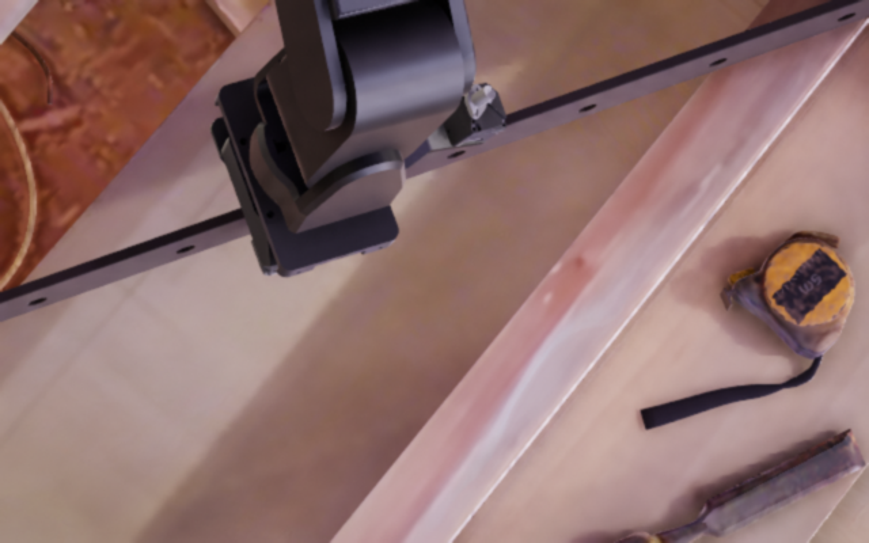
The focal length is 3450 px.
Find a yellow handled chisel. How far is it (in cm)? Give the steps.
Location: (769, 489)
Endpoints: (733, 487), (750, 523)
Span in the image = sqrt((750 - 733)^2 + (523 - 487)^2) = 40 px
Physical span: about 2.3 cm
Depth = focal length * physical span / span in the image = 3450 * 2.3 / 40 = 198.4 cm
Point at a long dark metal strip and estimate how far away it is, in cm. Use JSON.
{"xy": [549, 113], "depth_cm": 185.1}
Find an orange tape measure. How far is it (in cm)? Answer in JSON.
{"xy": [803, 316], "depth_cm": 189.2}
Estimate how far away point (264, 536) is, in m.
1.914
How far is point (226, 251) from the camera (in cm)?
194.6
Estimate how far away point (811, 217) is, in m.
1.934
